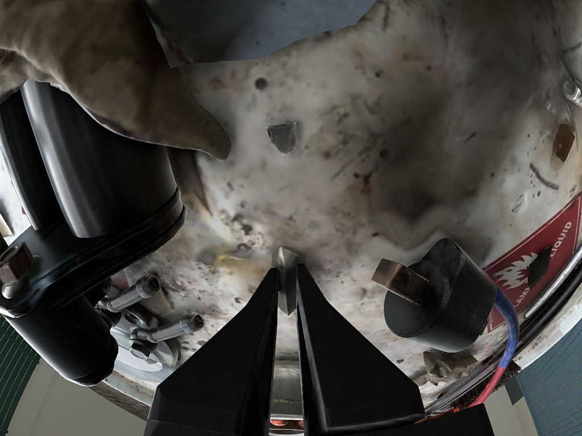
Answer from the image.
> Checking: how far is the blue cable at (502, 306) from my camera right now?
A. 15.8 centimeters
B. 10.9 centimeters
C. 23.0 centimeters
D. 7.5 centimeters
B.
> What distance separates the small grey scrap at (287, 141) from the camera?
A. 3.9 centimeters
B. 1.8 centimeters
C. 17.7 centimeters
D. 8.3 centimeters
D.
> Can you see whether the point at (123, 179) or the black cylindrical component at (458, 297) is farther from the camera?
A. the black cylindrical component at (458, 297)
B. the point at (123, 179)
A.
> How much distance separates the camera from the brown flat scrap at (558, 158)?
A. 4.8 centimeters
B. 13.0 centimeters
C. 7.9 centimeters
C.
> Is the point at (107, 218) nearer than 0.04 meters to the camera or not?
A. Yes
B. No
B.
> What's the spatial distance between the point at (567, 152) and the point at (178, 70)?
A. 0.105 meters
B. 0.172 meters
B.
